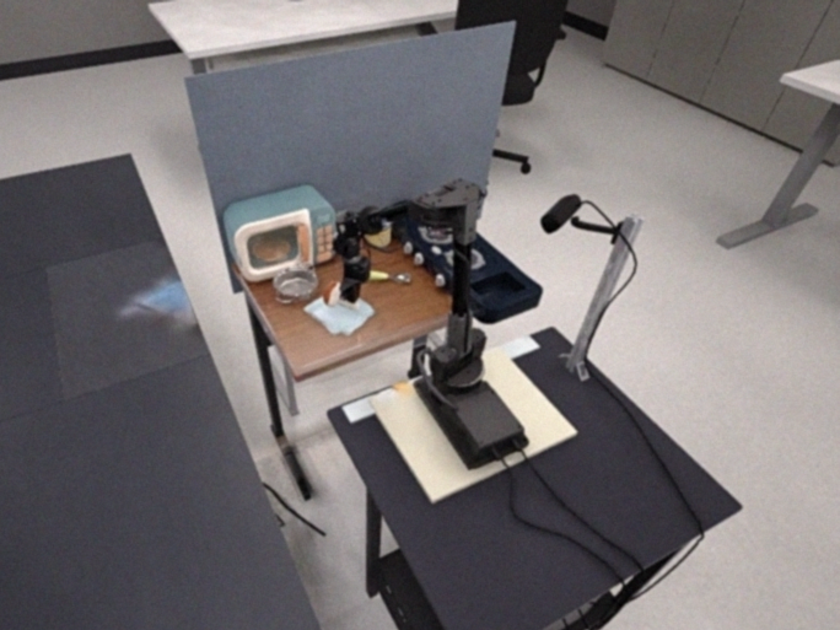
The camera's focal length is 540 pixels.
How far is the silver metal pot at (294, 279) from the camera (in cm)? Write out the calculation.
Real size: about 9.7 cm
Opposite edges: (276, 290), (317, 279)
Apparent size = sqrt((317 - 276)^2 + (290 - 279)^2) = 42 px
Distance = focal length * real size / apparent size = 540 * 9.7 / 42 = 124.7 cm
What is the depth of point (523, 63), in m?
2.412
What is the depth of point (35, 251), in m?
1.240
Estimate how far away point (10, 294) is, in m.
1.137
